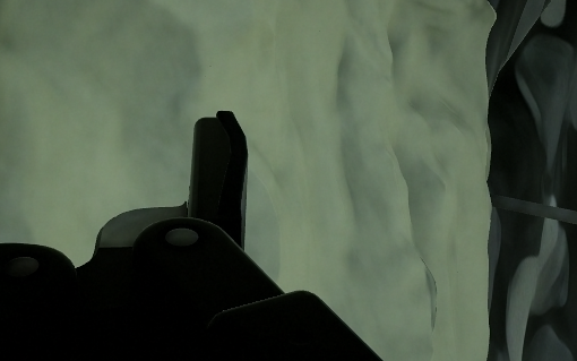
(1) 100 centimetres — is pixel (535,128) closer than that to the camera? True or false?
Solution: true
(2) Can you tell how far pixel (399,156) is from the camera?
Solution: approximately 36.4 centimetres
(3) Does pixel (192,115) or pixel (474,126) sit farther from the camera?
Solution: pixel (474,126)
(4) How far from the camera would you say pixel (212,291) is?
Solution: approximately 11.0 centimetres
